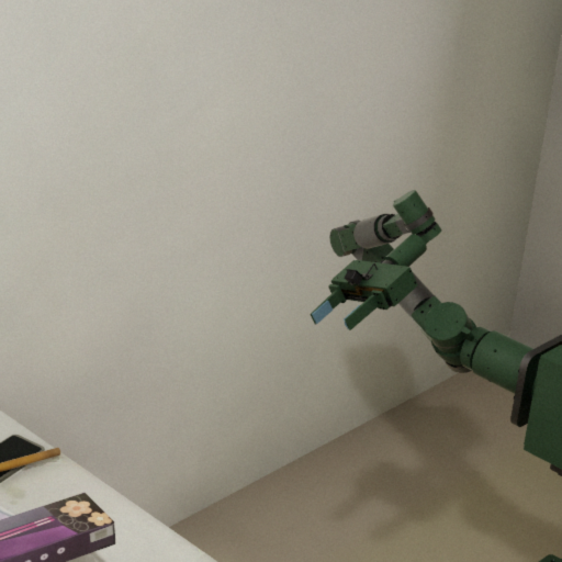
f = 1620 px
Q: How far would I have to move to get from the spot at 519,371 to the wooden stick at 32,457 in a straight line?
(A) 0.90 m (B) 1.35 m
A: A
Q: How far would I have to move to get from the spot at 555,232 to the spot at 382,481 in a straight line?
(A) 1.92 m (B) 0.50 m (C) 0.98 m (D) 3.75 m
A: C
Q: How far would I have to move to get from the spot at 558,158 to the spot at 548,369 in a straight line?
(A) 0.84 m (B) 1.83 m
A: B
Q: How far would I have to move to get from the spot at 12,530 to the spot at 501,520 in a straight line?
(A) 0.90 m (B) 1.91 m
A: B
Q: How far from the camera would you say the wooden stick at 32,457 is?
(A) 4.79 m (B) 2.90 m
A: B
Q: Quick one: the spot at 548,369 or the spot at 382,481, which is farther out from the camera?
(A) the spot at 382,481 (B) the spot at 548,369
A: A
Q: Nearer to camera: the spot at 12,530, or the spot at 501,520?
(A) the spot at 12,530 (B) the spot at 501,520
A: A
